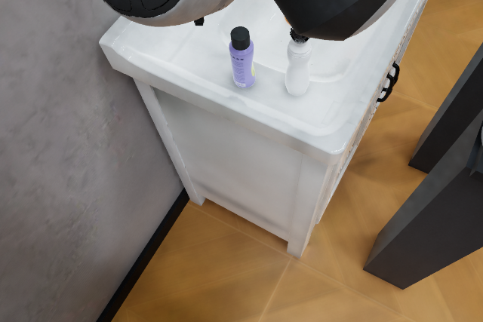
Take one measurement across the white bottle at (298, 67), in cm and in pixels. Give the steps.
Actual size ≈ 3.7 cm
Endpoints: (287, 67), (309, 68)
Size in pixels = √((309 − 287)² + (68 − 67)²) = 22 px
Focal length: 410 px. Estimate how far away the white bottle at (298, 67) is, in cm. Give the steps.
Depth = focal length × actual size / size in pixels = 410 × 3.7 / 22 = 69.0 cm
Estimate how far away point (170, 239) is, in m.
1.43
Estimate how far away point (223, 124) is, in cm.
82.6
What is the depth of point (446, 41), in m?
1.76
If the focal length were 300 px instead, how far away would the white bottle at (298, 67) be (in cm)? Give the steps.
Depth = focal length × actual size / size in pixels = 300 × 3.7 / 22 = 50.5 cm
